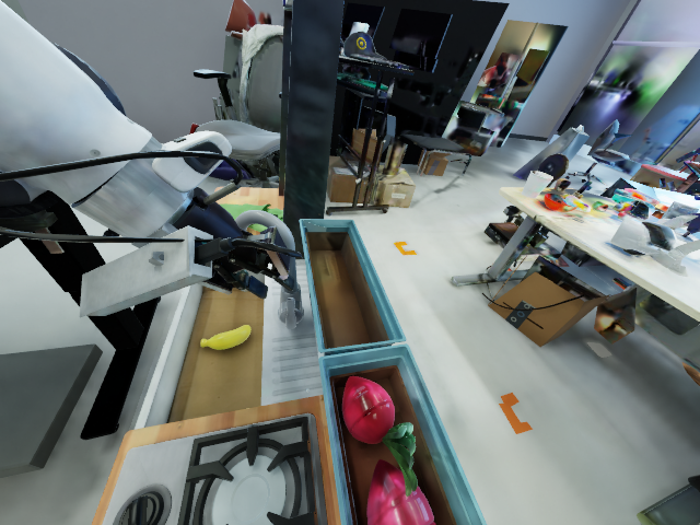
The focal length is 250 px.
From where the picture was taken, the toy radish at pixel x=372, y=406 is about 22.6 cm away.
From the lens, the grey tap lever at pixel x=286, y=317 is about 42.0 cm away.
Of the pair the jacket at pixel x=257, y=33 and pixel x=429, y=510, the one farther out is the jacket at pixel x=257, y=33.
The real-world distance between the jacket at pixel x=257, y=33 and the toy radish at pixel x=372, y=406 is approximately 209.1 cm.
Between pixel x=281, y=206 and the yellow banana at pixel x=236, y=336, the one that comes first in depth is the yellow banana at pixel x=236, y=336.
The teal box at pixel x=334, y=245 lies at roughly 48.7 cm from the camera.
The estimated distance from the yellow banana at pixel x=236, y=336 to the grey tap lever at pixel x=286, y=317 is 15.9 cm.
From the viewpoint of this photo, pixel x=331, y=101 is 41.2 cm away.
